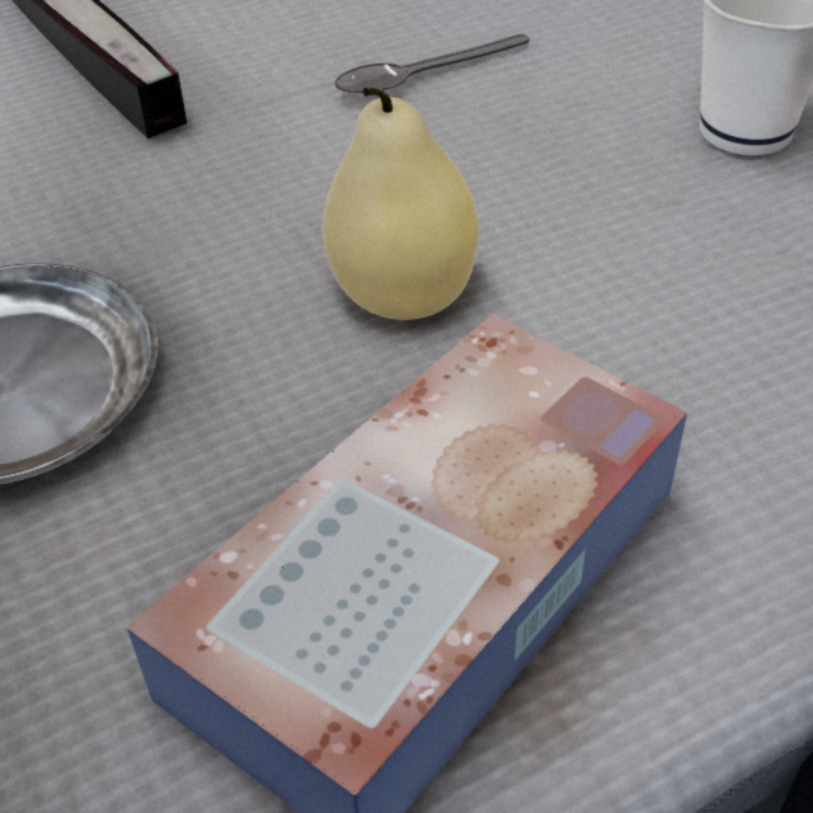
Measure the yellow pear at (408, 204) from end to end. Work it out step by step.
Actual size ~ 8.5 cm
Endpoints: (372, 313), (432, 135)
Size in the image = sqrt((432 - 372)**2 + (313 - 135)**2) = 188 px
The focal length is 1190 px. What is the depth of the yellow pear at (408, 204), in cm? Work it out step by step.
Distance from the camera = focal length * actual size / size in the image = 1190 * 8.5 / 188 = 53.8 cm
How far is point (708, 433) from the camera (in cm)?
51.8
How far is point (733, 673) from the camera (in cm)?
43.6
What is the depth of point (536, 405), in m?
0.462
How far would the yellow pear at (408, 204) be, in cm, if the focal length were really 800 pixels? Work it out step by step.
Distance from the camera = focal length * actual size / size in the image = 800 * 8.5 / 188 = 36.2 cm
